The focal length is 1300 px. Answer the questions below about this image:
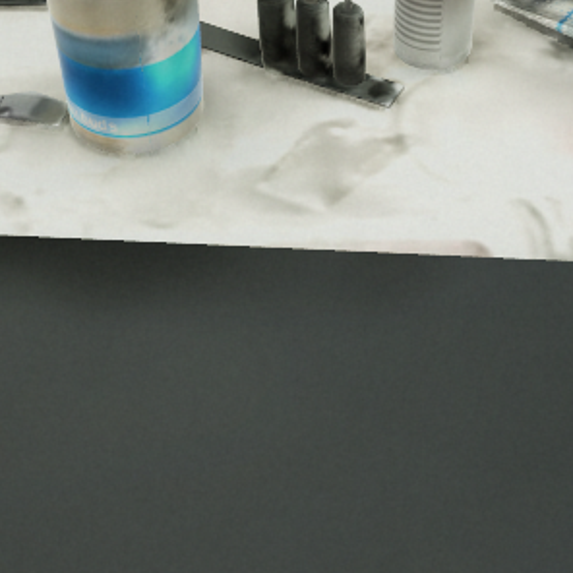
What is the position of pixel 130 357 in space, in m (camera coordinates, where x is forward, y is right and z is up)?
(0.350, -0.042, -0.019)

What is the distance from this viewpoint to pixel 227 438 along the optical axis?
1.078 feet

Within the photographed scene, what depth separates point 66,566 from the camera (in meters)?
0.304

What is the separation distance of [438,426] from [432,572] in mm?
43

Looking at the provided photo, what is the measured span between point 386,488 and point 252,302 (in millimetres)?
73

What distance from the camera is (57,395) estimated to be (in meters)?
0.341

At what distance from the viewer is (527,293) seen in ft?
1.185

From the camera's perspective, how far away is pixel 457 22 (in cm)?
43.2

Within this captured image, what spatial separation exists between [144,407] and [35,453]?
30mm

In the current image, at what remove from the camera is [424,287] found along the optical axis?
0.364 m

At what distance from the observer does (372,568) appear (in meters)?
0.299

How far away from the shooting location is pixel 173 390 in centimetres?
34.1

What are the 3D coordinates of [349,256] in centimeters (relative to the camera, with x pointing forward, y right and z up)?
(37.4, 1.8, 0.9)

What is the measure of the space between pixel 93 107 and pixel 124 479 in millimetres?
134

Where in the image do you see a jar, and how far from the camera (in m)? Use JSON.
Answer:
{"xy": [146, 80], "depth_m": 0.397}
